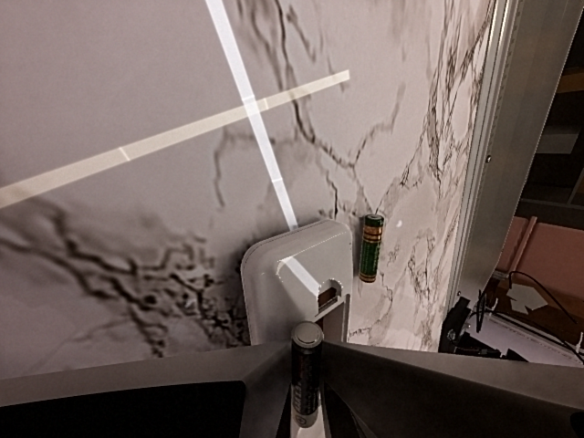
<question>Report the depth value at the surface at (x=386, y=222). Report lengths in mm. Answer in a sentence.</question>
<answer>The distance between the lens and the surface at (x=386, y=222) is 141 mm.</answer>
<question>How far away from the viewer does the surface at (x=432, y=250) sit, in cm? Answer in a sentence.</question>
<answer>Measured from the camera, the surface at (x=432, y=250) is 22.3 cm away.</answer>
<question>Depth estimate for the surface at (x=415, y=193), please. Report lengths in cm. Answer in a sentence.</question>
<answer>Relative to the camera, the surface at (x=415, y=193) sits at a depth of 15.8 cm.</answer>
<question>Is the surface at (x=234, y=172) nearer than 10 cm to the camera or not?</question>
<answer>Yes</answer>
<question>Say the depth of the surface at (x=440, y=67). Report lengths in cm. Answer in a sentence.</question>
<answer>Along the camera's viewing axis, the surface at (x=440, y=67) is 13.0 cm out.</answer>
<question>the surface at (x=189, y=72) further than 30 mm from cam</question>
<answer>Yes</answer>
